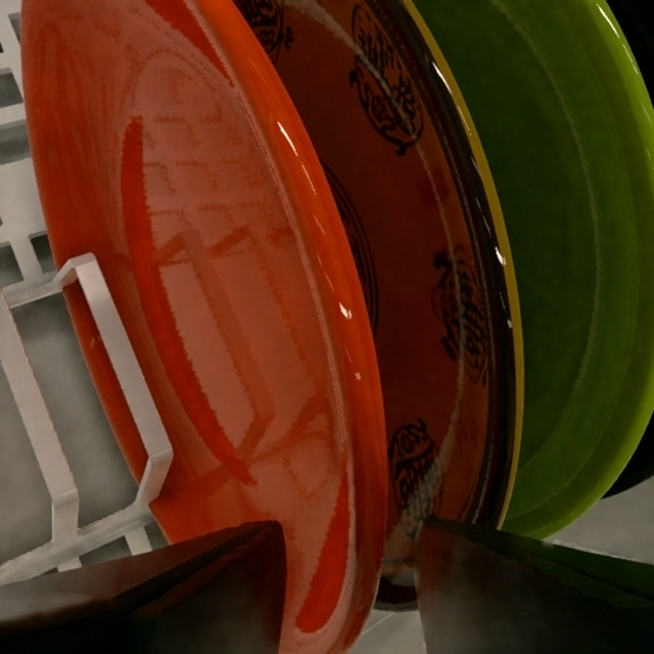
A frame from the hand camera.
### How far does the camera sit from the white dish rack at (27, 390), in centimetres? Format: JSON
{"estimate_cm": 15.1}

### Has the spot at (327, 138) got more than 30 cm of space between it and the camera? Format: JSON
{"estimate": false}

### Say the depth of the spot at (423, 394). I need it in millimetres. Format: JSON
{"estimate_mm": 122}

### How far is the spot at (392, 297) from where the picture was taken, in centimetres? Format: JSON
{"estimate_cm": 12.0}

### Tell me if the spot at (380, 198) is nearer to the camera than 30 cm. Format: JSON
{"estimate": true}

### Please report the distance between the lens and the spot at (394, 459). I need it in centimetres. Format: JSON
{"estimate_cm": 13.7}

